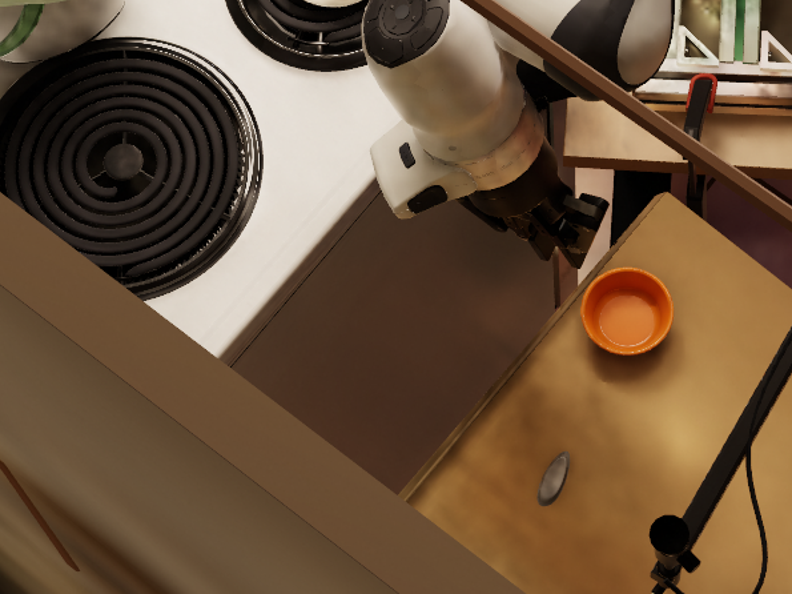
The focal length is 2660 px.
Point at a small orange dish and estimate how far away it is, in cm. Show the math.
Location: (636, 312)
Edges: (580, 311), (673, 311)
Span in the image = 673 - 580 = 93 px
Real span ≈ 7.7 cm
Depth = focal length × real span / span in the image = 2660 × 7.7 / 93 = 220.2 cm
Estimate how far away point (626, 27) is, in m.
1.861
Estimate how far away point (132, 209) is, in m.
2.294
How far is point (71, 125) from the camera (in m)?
2.292
